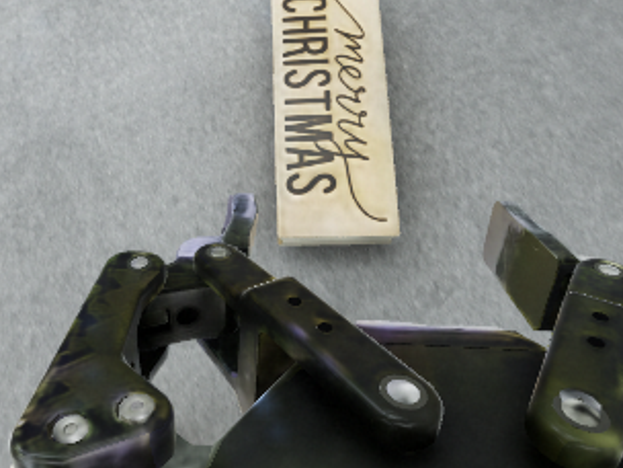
> what depth is the wooden block at pixel (341,70) at
Give it in centimeters.
approximately 23.3 cm
> How far apart, point to point, are the wooden block at pixel (341,70) and the surface at (152,243)? Give it in centimeters.
approximately 12.1 cm
> Which has the lower depth value, the surface at (152,243) or the surface at (236,226)?
the surface at (236,226)
